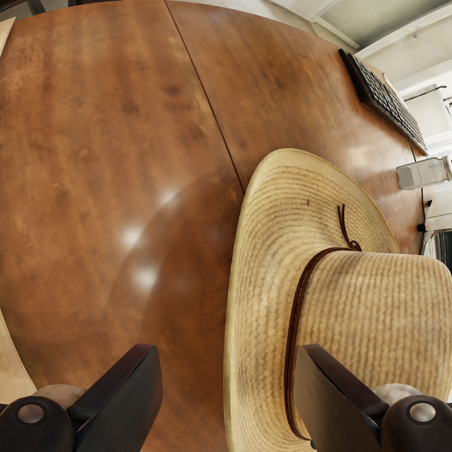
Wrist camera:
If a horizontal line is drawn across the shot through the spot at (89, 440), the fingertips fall above it.
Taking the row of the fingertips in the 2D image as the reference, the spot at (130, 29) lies above it.
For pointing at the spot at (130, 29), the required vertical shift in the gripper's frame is up.
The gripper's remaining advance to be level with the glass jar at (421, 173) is 7.7 inches.
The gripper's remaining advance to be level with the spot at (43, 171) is 1.1 inches.
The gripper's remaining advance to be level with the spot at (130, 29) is 1.5 inches.
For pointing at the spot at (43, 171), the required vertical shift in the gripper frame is up.
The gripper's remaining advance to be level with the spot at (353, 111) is 6.9 inches.
